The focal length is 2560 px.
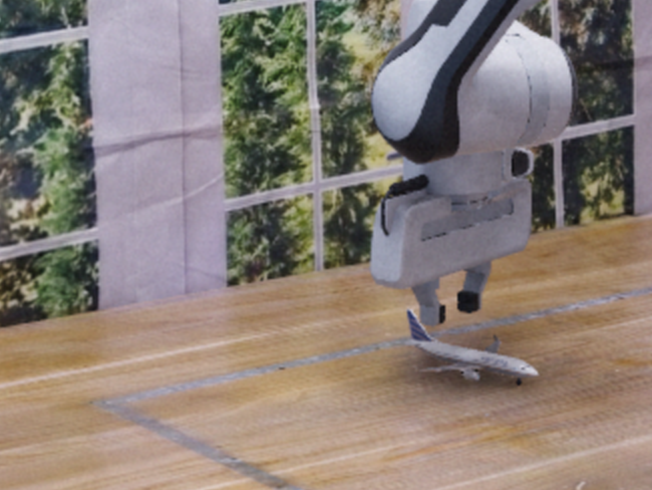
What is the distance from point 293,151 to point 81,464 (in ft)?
2.169

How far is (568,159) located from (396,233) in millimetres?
709

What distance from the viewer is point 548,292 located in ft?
8.535

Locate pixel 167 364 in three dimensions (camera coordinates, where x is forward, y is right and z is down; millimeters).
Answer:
(2345, -145, 109)

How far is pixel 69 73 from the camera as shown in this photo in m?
2.457

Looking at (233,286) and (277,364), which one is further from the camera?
(233,286)

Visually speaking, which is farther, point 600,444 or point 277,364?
point 277,364

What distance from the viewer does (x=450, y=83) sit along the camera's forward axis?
6.825 feet

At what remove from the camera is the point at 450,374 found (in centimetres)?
231.4

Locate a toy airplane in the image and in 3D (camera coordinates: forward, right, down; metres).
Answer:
(498, 364), at (2.281, 0.153, 0.106)

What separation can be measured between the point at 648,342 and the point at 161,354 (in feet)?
1.503

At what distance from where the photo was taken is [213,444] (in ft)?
6.936

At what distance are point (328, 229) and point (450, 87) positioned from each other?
2.049 feet

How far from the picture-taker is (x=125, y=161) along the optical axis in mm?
2516

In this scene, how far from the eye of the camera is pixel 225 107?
101.38 inches

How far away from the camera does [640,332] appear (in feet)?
8.047

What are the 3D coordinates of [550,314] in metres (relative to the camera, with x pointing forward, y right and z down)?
(2.518, 0.220, 0.068)
